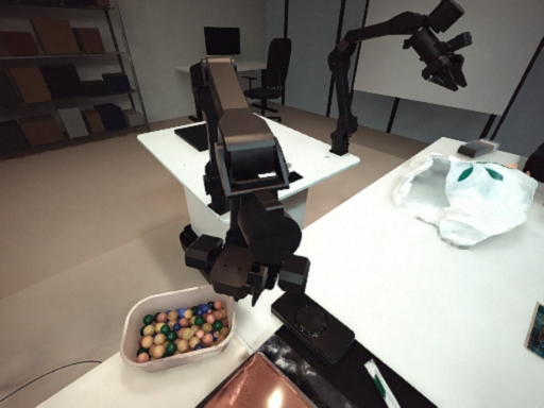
The range from the camera to the power bank at pixel <315, 323> is 440 mm.
The range from the camera to pixel <339, 130> is 1028 mm.
The range from the camera to the thin white strip at pixel <371, 369> is 388 mm.
The range from the camera to the white plastic bag at pixel <452, 197> is 715 mm.
The range from the camera to pixel <220, 403> is 353 mm.
The range from the camera to pixel <116, 396> is 367 mm.
Depth-wise, of pixel <529, 219> and pixel <29, 295>, the nearer is pixel <529, 219>.
Measured from the camera, the farther of pixel <86, 384> and pixel <521, 271> is pixel <521, 271>.
